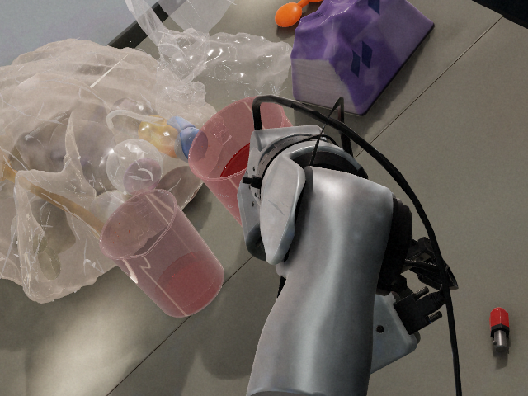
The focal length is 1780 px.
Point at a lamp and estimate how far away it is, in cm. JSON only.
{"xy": [498, 333], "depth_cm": 136.4}
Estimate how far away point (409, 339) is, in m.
1.218
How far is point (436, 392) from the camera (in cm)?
137.4
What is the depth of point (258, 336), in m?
1.519
